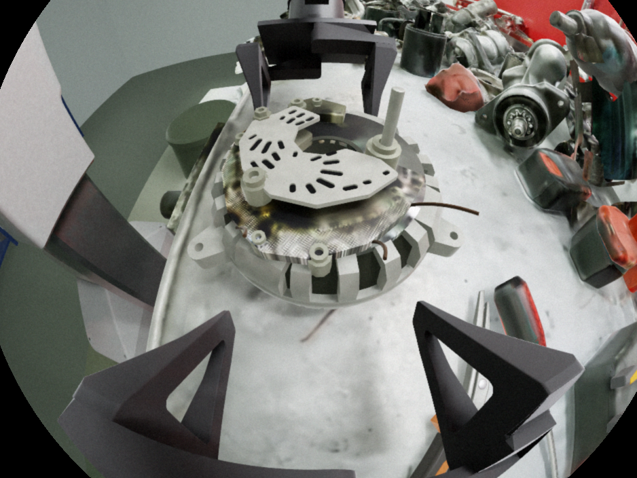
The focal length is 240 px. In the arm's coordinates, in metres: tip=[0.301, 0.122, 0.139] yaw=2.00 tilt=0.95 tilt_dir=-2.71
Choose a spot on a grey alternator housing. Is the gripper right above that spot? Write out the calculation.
Grey alternator housing: pixel (333, 195)
Where the gripper would land: (322, 332)
Gap right in the picture ≈ 0.005 m
Gap up in the picture ≈ 0.038 m
Picture right, in the arm's axes = (cos(yaw), sin(yaw)) = (cos(2.00), sin(2.00)) = (-0.416, 0.909)
Picture up, in the arm's axes = (-sin(yaw), cos(yaw)) = (-0.909, -0.416)
Move = gap right * picture right + gap up * picture up = 0.005 * (-0.416, 0.909) + 0.038 * (-0.909, -0.416) = (-0.037, -0.011) m
New position = tip + move = (0.301, 0.122) + (-0.037, -0.011) = (0.264, 0.111) m
Length of the move = sqrt((-0.037)^2 + (-0.011)^2) = 0.039 m
Lined up (within 0.02 m)? 0.039 >= 0.02, so no
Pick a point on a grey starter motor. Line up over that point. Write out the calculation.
Grey starter motor: pixel (517, 123)
Where the gripper would land: (322, 332)
Gap right in the picture ≈ 0.226 m
Gap up in the picture ≈ 0.175 m
Picture right, in the arm's axes = (cos(yaw), sin(yaw)) = (cos(2.00), sin(2.00)) = (-0.416, 0.909)
Picture up, in the arm's axes = (-sin(yaw), cos(yaw)) = (-0.909, -0.416)
Move = gap right * picture right + gap up * picture up = 0.226 * (-0.416, 0.909) + 0.175 * (-0.909, -0.416) = (-0.253, 0.133) m
New position = tip + move = (0.301, 0.122) + (-0.253, 0.133) = (0.048, 0.255) m
Length of the move = sqrt((-0.253)^2 + 0.133^2) = 0.286 m
Lined up to begin with (within 0.02 m)? 0.286 >= 0.02, so no
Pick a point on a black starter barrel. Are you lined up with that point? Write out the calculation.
Black starter barrel: pixel (426, 48)
Where the gripper would land: (322, 332)
Gap right in the picture ≈ 0.188 m
Gap up in the picture ≈ 0.394 m
Picture right, in the arm's axes = (cos(yaw), sin(yaw)) = (cos(2.00), sin(2.00)) = (-0.416, 0.909)
Picture up, in the arm's axes = (-sin(yaw), cos(yaw)) = (-0.909, -0.416)
Move = gap right * picture right + gap up * picture up = 0.188 * (-0.416, 0.909) + 0.394 * (-0.909, -0.416) = (-0.436, 0.007) m
New position = tip + move = (0.301, 0.122) + (-0.436, 0.007) = (-0.135, 0.129) m
Length of the move = sqrt((-0.436)^2 + 0.007^2) = 0.436 m
Lined up (within 0.02 m)? 0.436 >= 0.02, so no
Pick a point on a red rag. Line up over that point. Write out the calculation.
Red rag: pixel (464, 96)
Where the gripper would land: (322, 332)
Gap right in the picture ≈ 0.208 m
Gap up in the picture ≈ 0.271 m
Picture right, in the arm's axes = (cos(yaw), sin(yaw)) = (cos(2.00), sin(2.00)) = (-0.416, 0.909)
Picture up, in the arm's axes = (-sin(yaw), cos(yaw)) = (-0.909, -0.416)
Move = gap right * picture right + gap up * picture up = 0.208 * (-0.416, 0.909) + 0.271 * (-0.909, -0.416) = (-0.333, 0.076) m
New position = tip + move = (0.301, 0.122) + (-0.333, 0.076) = (-0.032, 0.198) m
Length of the move = sqrt((-0.333)^2 + 0.076^2) = 0.342 m
Lined up to begin with (within 0.02 m)? 0.342 >= 0.02, so no
